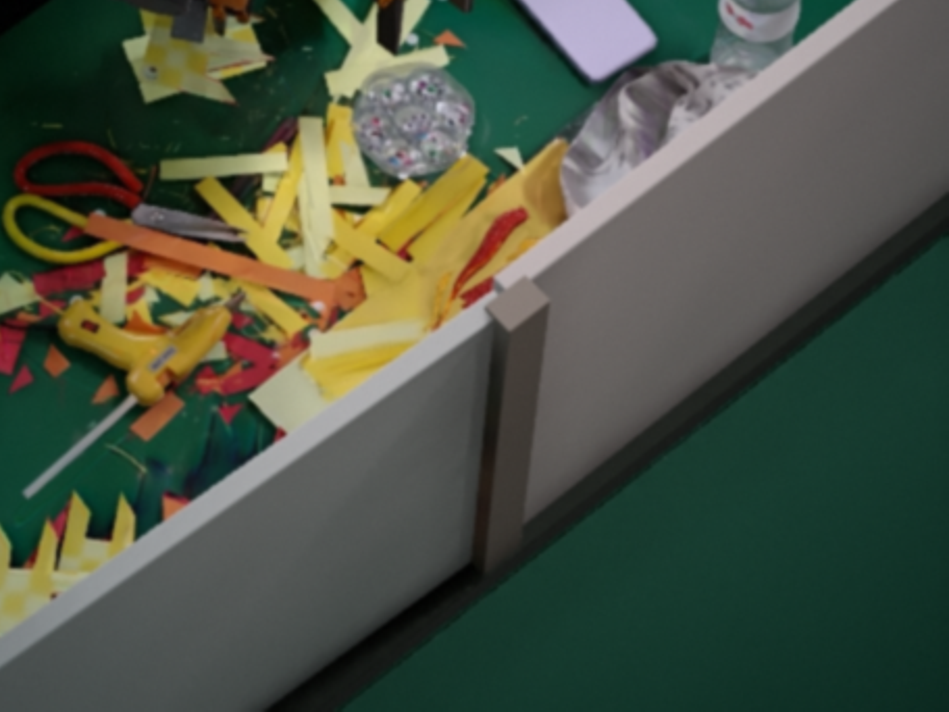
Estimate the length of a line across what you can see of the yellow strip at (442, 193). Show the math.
True size: about 10.8 cm
Edges: (385, 245), (478, 161)
Apparent size = sqrt((478 - 385)^2 + (245 - 161)^2) = 125 px
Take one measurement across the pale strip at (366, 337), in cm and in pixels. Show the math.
True size: about 9.3 cm
Edges: (312, 347), (424, 327)
Apparent size = sqrt((424 - 312)^2 + (347 - 327)^2) = 114 px
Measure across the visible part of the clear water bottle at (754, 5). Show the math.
True size: about 6.4 cm
Edges: (720, 0), (798, 12)
Apparent size = sqrt((798 - 720)^2 + (12 - 0)^2) = 79 px
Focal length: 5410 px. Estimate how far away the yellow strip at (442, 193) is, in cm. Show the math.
Depth = focal length * true size / apparent size = 5410 * 10.8 / 125 = 467.4 cm
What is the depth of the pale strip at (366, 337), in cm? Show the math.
Depth = focal length * true size / apparent size = 5410 * 9.3 / 114 = 441.3 cm
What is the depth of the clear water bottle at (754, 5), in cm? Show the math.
Depth = focal length * true size / apparent size = 5410 * 6.4 / 79 = 438.3 cm
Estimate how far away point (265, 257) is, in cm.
443.8
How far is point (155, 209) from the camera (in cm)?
445.2
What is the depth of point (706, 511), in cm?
434.5
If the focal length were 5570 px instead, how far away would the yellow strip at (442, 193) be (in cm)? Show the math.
Depth = focal length * true size / apparent size = 5570 * 10.8 / 125 = 481.2 cm
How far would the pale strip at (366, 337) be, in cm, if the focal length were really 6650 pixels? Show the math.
Depth = focal length * true size / apparent size = 6650 * 9.3 / 114 = 542.5 cm
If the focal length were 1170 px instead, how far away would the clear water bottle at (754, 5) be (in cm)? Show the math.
Depth = focal length * true size / apparent size = 1170 * 6.4 / 79 = 94.8 cm
